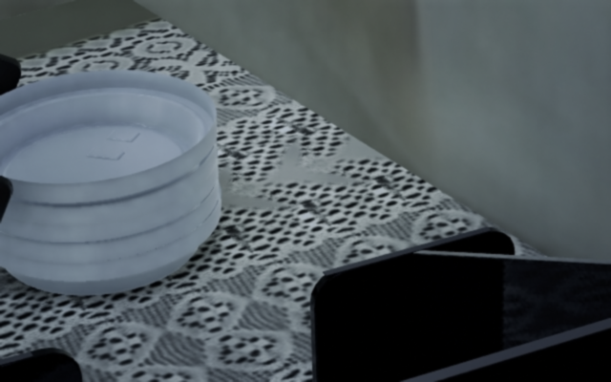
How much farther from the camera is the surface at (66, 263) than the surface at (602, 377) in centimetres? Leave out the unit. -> 27.2
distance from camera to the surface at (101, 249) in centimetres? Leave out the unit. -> 51.9
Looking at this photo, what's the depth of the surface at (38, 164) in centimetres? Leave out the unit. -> 55.3
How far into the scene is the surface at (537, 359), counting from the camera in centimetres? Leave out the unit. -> 24.2
